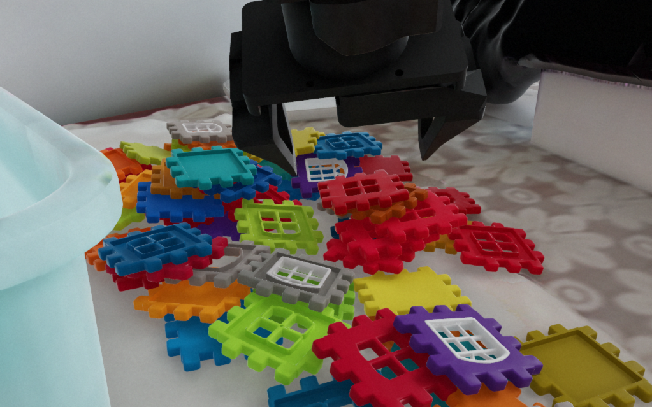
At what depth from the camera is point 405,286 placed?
1.046 ft

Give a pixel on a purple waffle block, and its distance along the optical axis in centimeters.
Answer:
[496,378], 23.6 centimeters

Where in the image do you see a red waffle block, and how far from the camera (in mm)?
(370,187), 381 mm

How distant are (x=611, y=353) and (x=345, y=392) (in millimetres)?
135

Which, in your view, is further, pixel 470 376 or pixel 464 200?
pixel 464 200

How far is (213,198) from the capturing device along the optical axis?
39.0cm

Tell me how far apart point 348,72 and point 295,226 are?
0.152 m

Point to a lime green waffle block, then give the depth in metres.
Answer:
[231,333], 0.270 metres

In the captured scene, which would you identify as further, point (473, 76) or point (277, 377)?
point (473, 76)

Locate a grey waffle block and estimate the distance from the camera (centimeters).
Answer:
(334, 291), 29.9 centimeters

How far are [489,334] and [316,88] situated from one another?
0.139 meters

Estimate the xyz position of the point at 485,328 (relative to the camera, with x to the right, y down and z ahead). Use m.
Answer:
(0.076, 0.059, 0.272)

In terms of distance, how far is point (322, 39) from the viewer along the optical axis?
228mm

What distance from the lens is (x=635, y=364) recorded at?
0.885 feet

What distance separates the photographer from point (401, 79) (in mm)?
252

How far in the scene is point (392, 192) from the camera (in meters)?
0.366

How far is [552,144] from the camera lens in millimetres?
557

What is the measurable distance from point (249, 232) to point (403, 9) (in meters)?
0.184

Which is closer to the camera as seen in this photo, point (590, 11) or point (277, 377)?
point (277, 377)

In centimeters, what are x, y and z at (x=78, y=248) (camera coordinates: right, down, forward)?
(-6.3, 1.2, 14.7)

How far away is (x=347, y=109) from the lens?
0.264 metres
